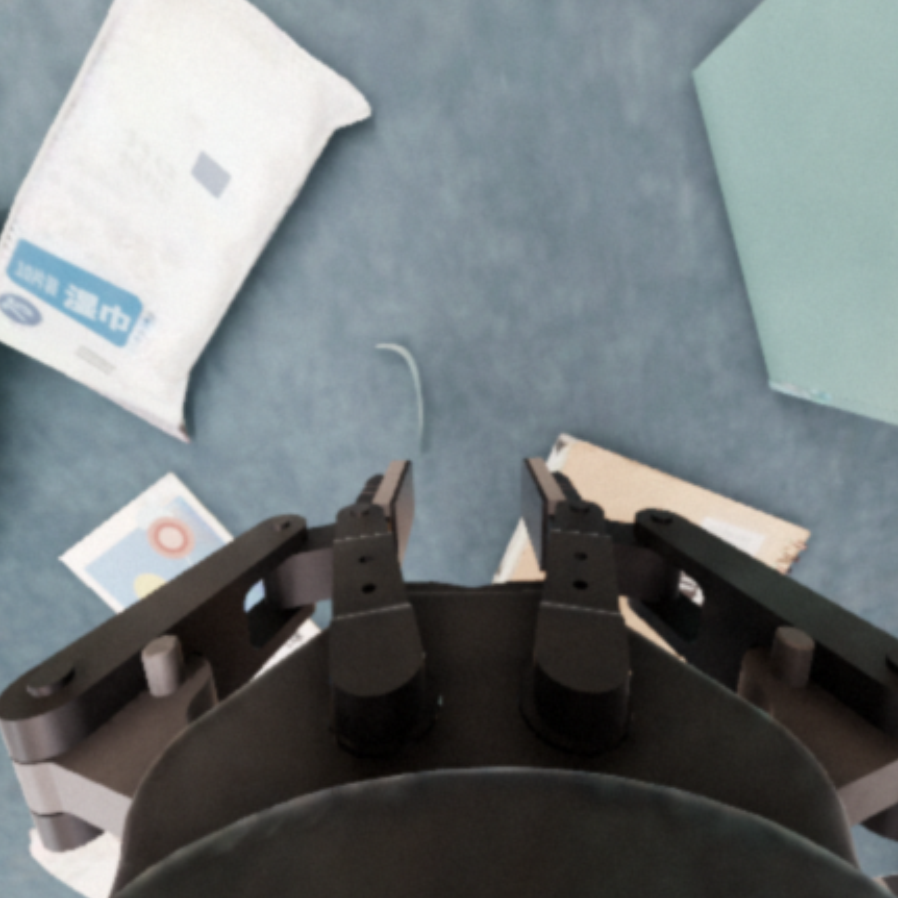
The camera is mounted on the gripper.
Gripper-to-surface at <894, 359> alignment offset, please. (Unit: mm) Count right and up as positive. 155, 43
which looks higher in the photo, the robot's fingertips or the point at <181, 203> the point at <181, 203>
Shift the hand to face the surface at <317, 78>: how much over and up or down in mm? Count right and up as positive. -65, 157
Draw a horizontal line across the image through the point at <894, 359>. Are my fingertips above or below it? below
